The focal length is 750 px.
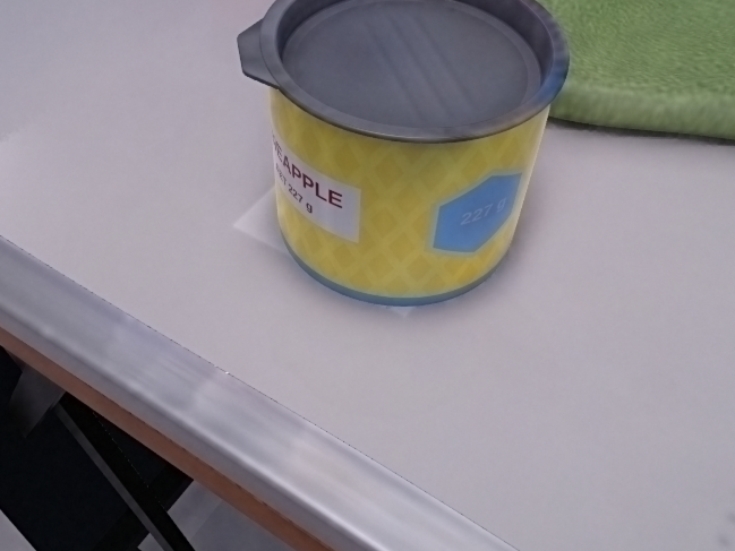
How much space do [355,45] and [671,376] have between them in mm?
106

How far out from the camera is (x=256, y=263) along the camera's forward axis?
194 millimetres

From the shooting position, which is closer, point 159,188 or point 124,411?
point 124,411

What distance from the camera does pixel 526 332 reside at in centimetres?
18.3

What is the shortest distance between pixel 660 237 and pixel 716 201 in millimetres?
24

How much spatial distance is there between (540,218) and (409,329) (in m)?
0.054

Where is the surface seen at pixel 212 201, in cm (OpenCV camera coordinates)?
(-4.3, -2.1, 20.7)

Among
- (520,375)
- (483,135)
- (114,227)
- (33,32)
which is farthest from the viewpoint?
(33,32)

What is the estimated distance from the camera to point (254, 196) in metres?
0.209

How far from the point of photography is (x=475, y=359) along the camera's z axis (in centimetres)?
17.8

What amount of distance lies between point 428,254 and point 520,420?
0.139 ft

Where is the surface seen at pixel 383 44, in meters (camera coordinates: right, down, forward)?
(0.004, -0.054, 0.174)

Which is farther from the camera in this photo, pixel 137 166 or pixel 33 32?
pixel 33 32

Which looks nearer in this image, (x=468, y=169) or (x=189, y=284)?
(x=468, y=169)

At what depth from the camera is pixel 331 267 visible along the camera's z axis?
0.597 feet

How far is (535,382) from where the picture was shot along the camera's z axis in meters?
0.174

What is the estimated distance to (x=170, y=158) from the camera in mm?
218

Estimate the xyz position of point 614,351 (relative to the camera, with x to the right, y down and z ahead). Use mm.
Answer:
(59, 18, 181)

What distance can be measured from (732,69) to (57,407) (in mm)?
485

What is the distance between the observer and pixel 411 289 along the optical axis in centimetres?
18.1

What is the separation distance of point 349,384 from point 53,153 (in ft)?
0.383

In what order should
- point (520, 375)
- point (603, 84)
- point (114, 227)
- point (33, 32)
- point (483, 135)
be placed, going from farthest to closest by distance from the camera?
point (33, 32) → point (603, 84) → point (114, 227) → point (520, 375) → point (483, 135)

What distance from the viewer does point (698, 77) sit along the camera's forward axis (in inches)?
9.00
